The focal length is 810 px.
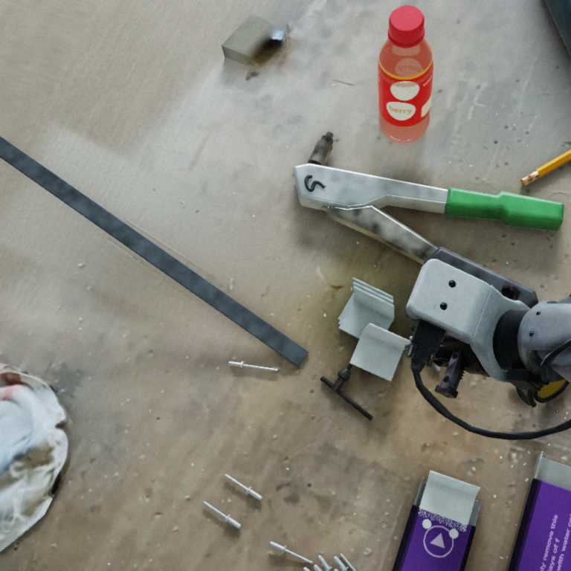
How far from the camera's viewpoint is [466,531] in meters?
0.671

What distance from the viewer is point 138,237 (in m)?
0.792

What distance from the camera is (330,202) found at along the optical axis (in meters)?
0.808

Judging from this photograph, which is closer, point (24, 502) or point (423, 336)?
point (423, 336)

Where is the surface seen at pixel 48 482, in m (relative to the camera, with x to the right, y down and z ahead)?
(-0.218, 0.181, 0.745)

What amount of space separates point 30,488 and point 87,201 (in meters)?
0.278

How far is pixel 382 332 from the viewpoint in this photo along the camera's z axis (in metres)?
0.735

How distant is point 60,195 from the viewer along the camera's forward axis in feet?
2.624

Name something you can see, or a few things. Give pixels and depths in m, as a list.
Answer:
- long purple beam (425,543): 0.672 m
- angle bracket (367,355): 0.754 m
- red drink bottle (413,90): 0.760 m
- long black bar (236,314): 0.776 m
- black chuck key (346,374): 0.748 m
- rivet gun (321,185): 0.814 m

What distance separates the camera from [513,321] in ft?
1.980

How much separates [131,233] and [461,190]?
0.326 metres

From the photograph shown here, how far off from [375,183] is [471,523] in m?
0.335

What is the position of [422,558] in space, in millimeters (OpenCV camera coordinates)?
(113, 226, 667)

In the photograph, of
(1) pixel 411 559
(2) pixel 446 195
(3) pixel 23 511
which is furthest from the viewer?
(2) pixel 446 195

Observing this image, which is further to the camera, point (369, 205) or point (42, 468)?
point (369, 205)

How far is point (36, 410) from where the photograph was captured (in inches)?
29.51

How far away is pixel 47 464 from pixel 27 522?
0.054 meters

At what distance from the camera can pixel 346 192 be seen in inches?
31.86
